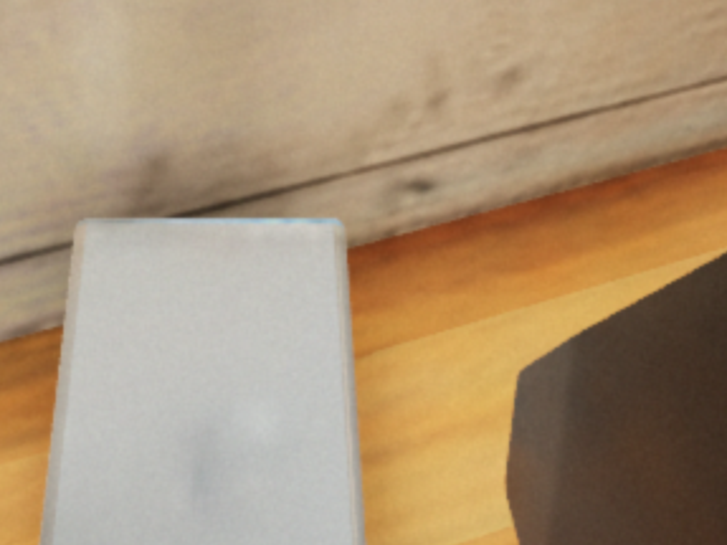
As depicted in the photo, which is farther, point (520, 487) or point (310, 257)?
point (310, 257)

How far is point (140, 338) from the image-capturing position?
136 millimetres

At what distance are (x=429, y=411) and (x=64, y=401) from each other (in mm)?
53

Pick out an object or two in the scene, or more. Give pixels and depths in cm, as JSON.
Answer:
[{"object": "bridge block", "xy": [168, 434], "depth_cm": 12.8}]

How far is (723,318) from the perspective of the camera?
0.065m

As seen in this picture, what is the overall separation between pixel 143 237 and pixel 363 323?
0.041 m

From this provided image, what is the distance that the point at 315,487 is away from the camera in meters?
0.126

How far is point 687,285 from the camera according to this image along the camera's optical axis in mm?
69

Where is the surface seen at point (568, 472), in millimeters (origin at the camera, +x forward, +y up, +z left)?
(91, -13, -13)

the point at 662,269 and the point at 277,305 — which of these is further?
the point at 662,269

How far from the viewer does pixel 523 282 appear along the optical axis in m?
0.183

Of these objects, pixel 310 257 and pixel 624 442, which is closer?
pixel 624 442

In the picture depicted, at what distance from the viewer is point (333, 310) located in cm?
14.0

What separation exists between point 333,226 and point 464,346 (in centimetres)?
3.5

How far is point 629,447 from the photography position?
7.8cm

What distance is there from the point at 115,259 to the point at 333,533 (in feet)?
0.128

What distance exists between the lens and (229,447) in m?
0.128

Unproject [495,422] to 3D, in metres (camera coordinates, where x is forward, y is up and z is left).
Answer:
(0.168, -0.018, -0.016)
